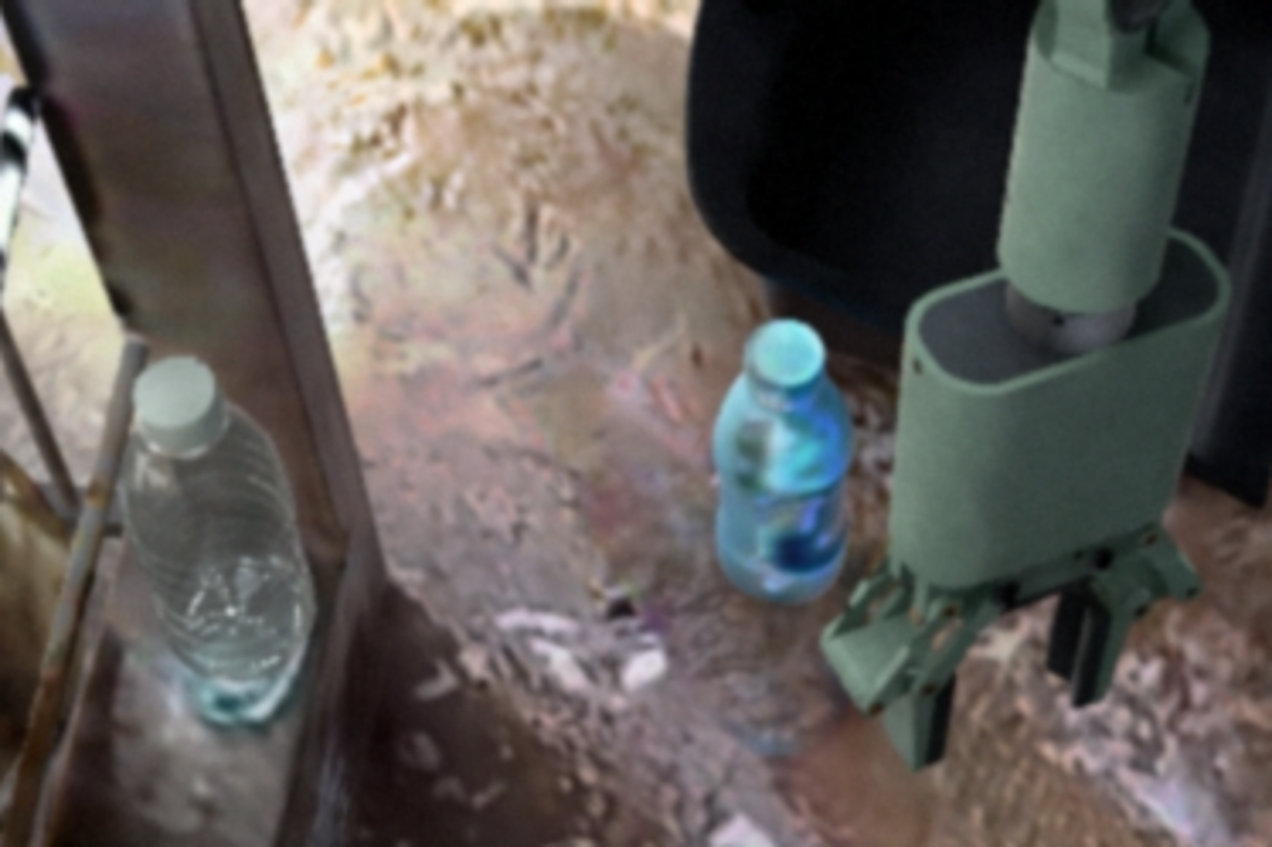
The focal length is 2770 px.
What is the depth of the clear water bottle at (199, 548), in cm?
100.4
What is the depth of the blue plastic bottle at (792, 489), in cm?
115.2
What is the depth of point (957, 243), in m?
1.29
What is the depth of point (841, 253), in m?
1.29
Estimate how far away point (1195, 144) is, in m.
1.31
